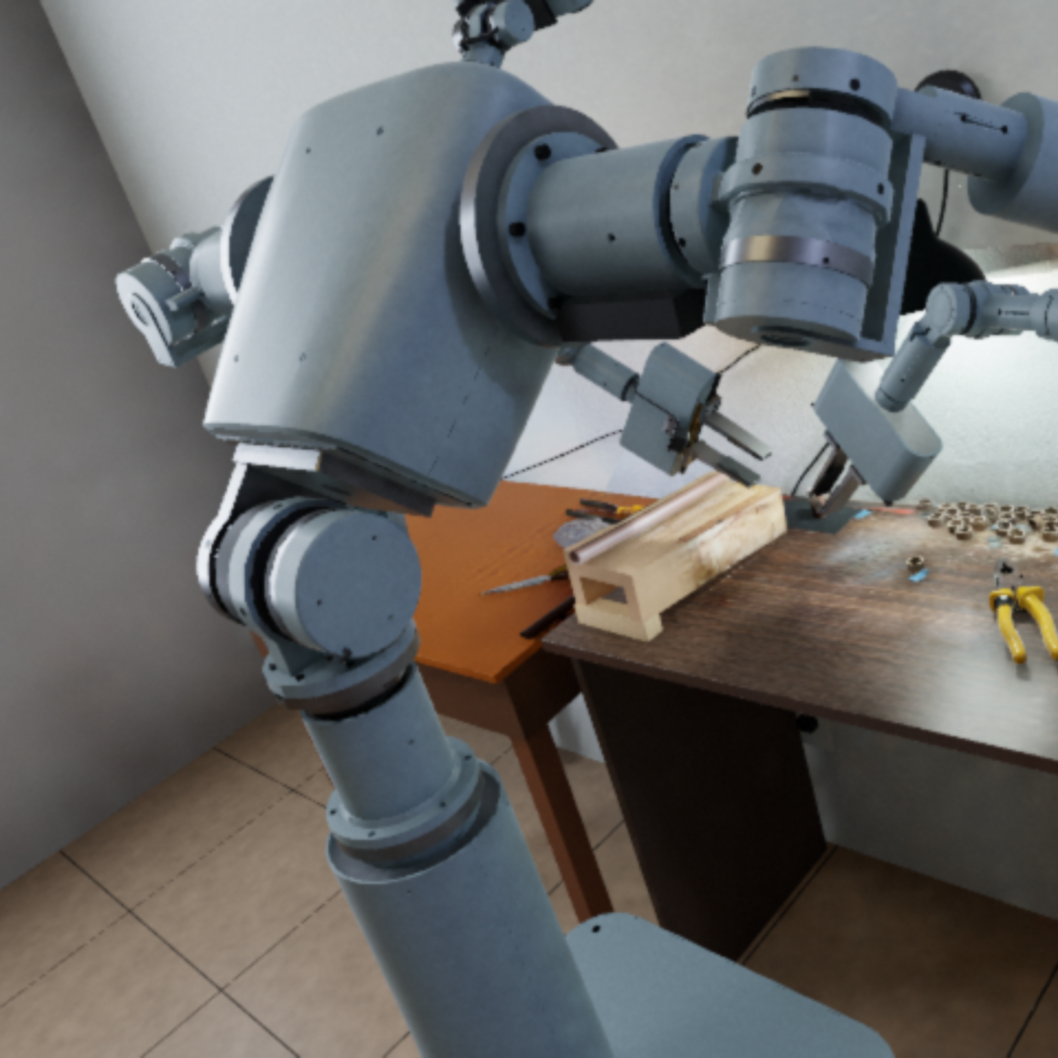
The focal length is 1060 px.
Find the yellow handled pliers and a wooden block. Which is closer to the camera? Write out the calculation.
Yellow handled pliers: pixel (1003, 580), depth ≈ 121.3 cm
Wooden block: pixel (688, 534), depth ≈ 138.9 cm
Depths: 121.3 < 138.9
Closer to the camera: yellow handled pliers
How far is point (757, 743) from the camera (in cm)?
176.3
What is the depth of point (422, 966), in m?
0.898
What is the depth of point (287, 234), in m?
0.829
